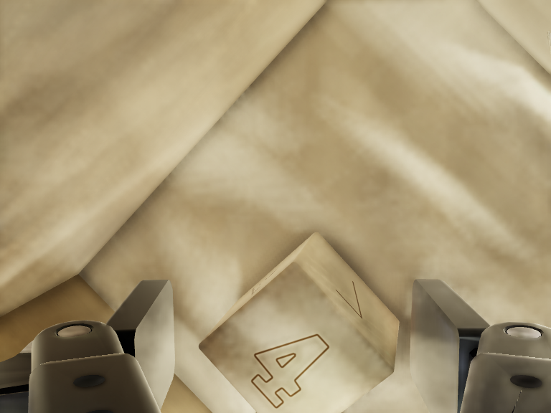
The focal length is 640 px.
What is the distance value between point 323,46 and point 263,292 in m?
0.06

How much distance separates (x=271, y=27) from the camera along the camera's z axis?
5.04 inches

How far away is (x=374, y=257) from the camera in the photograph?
15.7 centimetres

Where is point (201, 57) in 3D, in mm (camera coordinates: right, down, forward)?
(-12, -25, 107)

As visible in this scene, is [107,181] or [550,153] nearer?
[107,181]

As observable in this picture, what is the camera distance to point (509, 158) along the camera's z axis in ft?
0.48

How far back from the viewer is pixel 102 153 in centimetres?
10.6

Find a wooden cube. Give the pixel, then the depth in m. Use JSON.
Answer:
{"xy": [288, 350], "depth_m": 0.134}

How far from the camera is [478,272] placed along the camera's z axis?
0.15m

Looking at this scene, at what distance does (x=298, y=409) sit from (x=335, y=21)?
8.7cm

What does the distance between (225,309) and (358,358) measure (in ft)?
0.16

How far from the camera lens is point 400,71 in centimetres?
14.8

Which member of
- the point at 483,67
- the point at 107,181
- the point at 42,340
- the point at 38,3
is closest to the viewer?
the point at 38,3

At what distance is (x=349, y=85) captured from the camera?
15.1cm

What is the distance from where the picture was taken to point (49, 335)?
92 mm

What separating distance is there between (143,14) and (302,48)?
0.08 metres

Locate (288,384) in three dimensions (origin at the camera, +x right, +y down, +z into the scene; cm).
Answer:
(0.3, 3.8, 13.5)

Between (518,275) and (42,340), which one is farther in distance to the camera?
(518,275)
